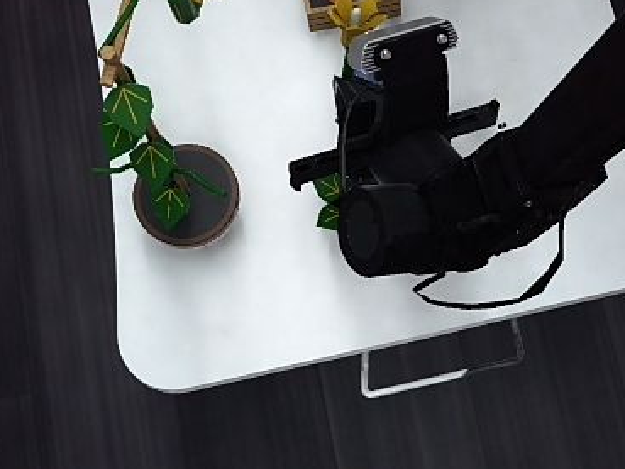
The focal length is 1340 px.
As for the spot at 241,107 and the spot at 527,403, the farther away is the spot at 527,403.
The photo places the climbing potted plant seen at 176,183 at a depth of 1.032 metres.
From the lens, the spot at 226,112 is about 1.143 metres away.
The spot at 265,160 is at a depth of 1.128 metres.
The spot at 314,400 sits 1.735 metres from the camera.
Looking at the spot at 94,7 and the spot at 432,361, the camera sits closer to the spot at 94,7.
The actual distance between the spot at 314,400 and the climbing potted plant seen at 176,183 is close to 0.755 metres.
